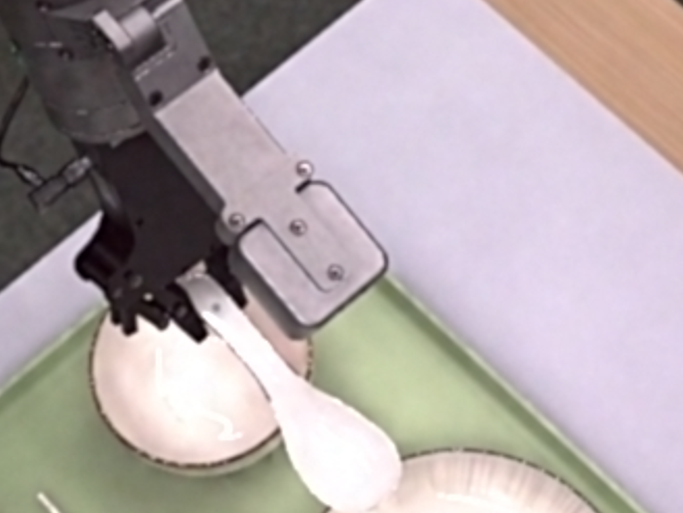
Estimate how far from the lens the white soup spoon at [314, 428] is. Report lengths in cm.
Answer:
66.1
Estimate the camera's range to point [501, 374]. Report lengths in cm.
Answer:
79.0
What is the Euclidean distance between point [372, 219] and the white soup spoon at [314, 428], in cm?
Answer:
19.7
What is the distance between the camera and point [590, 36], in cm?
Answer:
91.2
